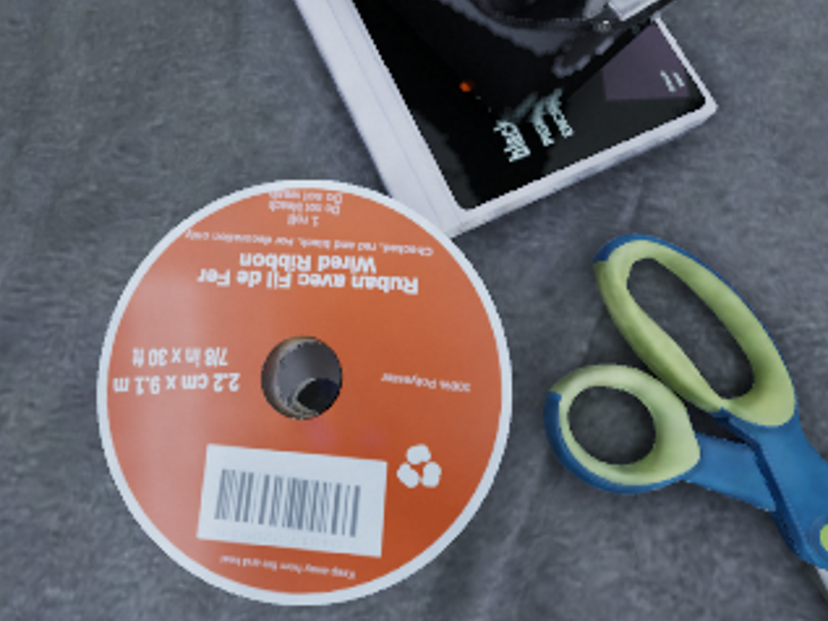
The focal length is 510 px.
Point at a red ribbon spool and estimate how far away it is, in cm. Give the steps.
Pixel: (374, 450)
Edges: (304, 180), (304, 605)
Span in pixels = 605 − 180 = 425 px
Real span ≈ 10.0 cm
Depth = focal length × real span ÷ span in pixels = 510 × 10.0 ÷ 425 = 12.0 cm
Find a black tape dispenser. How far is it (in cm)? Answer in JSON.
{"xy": [502, 22], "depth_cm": 14.7}
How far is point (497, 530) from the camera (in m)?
0.173
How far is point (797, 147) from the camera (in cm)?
20.4
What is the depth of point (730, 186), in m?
0.202
